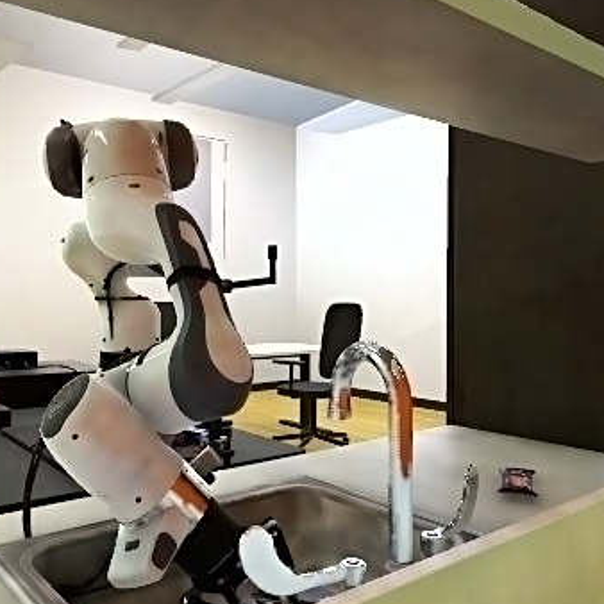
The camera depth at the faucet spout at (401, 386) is 54.3 centimeters.
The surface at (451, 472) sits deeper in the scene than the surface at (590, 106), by 37.6 centimeters.
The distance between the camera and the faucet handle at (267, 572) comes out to 48.1 centimeters.
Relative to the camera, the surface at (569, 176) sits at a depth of 122.7 centimeters.
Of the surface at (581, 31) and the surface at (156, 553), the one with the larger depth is the surface at (581, 31).
